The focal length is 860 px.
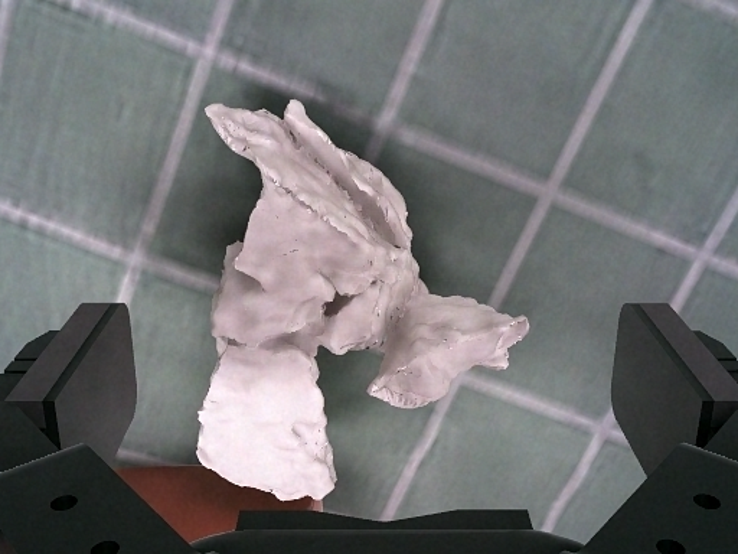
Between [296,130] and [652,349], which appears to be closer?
[652,349]

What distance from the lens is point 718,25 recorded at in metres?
0.173

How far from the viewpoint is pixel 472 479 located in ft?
0.692

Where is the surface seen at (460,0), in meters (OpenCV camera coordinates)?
(0.018, -0.055, 0.171)

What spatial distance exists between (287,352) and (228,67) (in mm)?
60

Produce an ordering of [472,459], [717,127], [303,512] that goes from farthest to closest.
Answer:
[472,459]
[717,127]
[303,512]

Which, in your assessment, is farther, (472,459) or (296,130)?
(472,459)

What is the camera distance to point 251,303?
15.5 centimetres

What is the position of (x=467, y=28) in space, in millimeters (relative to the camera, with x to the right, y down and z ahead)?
(20, -50, 173)

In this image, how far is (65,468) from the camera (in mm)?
87

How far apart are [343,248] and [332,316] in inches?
0.57

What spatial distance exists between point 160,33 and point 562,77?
3.23 inches

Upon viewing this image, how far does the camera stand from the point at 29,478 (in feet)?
0.280

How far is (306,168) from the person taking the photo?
6.34 inches

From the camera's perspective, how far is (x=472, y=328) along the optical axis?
0.161 metres

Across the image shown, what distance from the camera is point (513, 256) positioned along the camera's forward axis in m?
0.190

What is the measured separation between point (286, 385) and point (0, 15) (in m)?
0.092
